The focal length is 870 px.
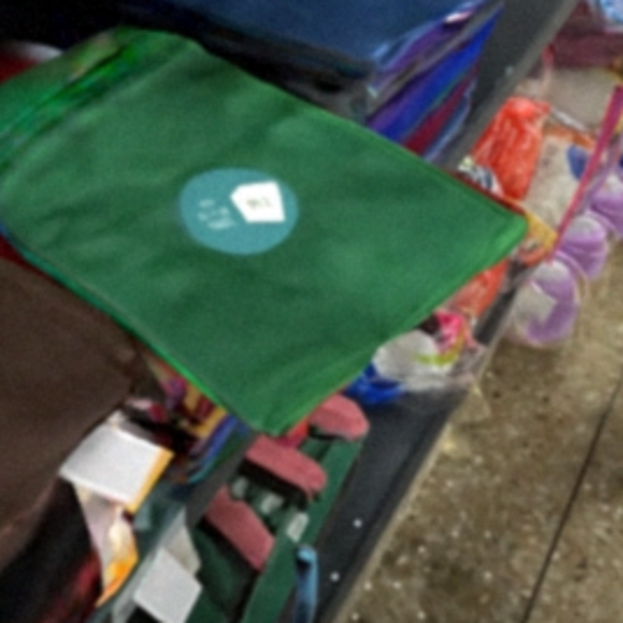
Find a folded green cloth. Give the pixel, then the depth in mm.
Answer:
(280, 240), 473 mm

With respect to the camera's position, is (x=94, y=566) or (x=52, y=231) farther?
(x=52, y=231)

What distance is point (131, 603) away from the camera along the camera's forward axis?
49.2 centimetres

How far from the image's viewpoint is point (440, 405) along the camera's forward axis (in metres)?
1.079

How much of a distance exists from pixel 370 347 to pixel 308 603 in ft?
0.943

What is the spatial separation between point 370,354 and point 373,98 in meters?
0.235

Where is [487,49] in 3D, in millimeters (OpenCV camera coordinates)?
(178, -270, 909)

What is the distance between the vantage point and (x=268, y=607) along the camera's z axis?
2.754ft

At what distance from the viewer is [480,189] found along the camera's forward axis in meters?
0.526

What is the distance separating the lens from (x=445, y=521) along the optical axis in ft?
3.664

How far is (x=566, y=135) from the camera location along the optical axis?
1372mm

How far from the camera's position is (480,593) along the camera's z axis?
105.0 centimetres

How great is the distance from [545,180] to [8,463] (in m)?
1.086

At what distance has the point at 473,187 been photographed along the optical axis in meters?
0.527

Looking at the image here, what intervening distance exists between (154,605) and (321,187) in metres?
0.255

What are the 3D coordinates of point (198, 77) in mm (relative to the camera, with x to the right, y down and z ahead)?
(-79, -161, 591)
